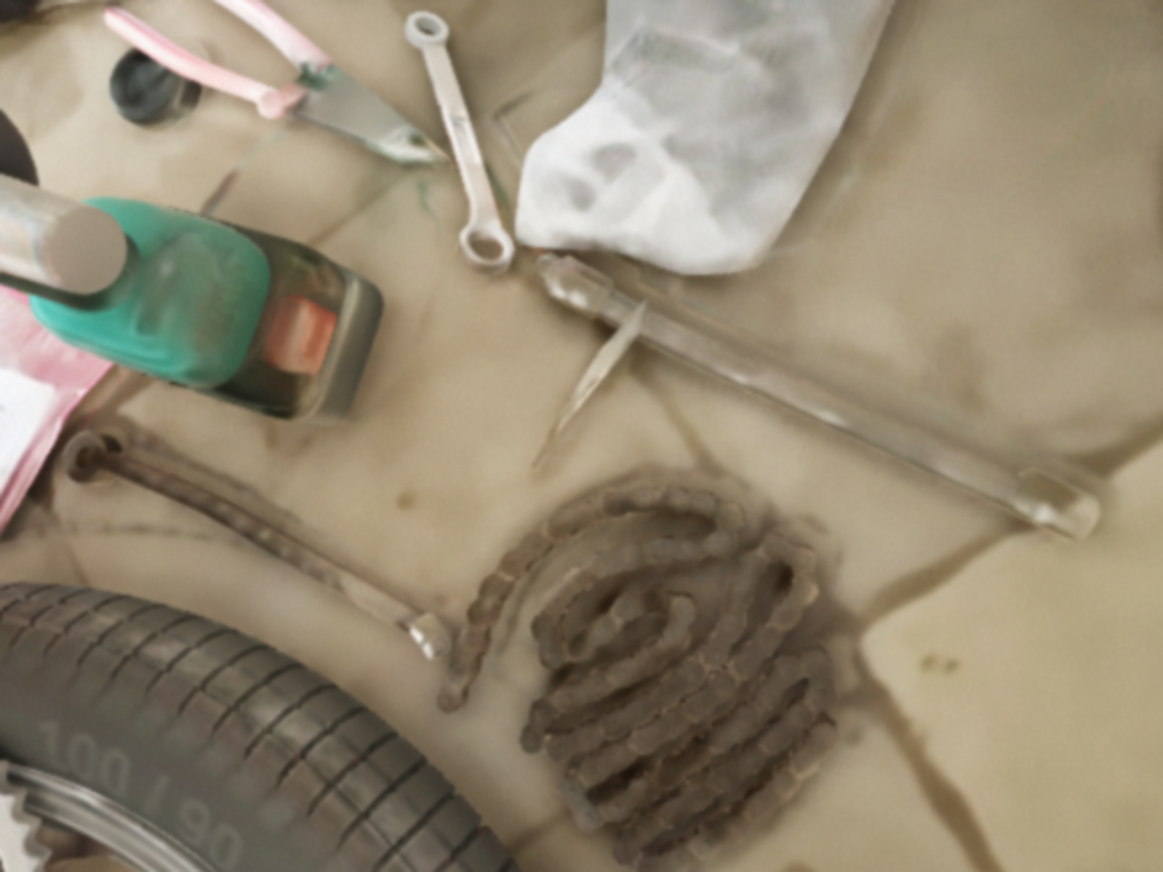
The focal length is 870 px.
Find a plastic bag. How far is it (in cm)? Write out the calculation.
Pixel: (726, 24)
Endpoints: (607, 16), (846, 115)
Apparent size = sqrt((846 - 607)^2 + (115 - 16)^2) = 259 px
Actual size ≈ 11.7 cm
Distance from the camera = focal length * actual size / apparent size = 870 * 11.7 / 259 = 39.3 cm
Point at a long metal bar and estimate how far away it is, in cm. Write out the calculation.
Pixel: (752, 374)
Endpoints: (645, 316), (1094, 523)
Apparent size = sqrt((1094 - 645)^2 + (523 - 316)^2) = 494 px
Actual size ≈ 19.1 cm
Distance from the camera = focal length * actual size / apparent size = 870 * 19.1 / 494 = 33.6 cm
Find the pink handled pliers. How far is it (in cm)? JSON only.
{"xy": [307, 94], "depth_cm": 42.2}
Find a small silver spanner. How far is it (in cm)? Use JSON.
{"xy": [477, 177], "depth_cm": 40.5}
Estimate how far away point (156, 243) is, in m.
0.334
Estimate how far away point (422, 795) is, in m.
0.329
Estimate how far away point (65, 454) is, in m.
0.422
